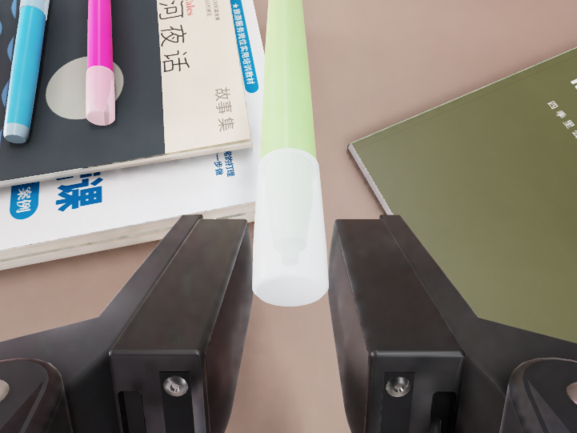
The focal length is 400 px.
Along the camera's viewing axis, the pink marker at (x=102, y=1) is 25.7 cm out.
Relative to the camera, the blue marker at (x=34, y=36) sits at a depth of 24.9 cm.
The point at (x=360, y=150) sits 27.2 cm from the camera.
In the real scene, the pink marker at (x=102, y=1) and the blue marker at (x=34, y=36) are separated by 4.8 cm, point to point.
